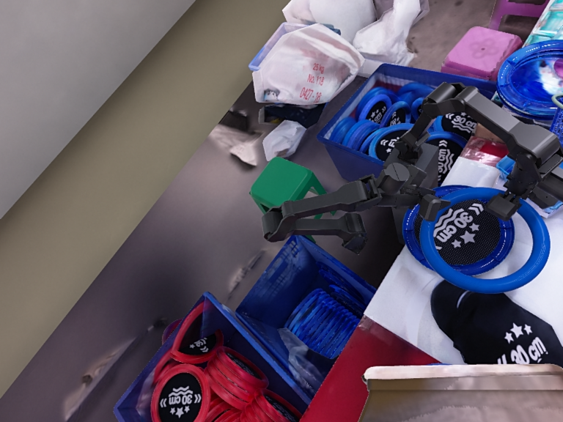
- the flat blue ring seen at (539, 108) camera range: 111 centimeters
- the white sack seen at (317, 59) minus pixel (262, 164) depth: -42 centimeters
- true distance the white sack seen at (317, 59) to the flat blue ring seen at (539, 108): 128 centimeters
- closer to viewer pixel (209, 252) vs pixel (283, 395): pixel (283, 395)
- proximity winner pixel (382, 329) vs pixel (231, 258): pixel (382, 329)
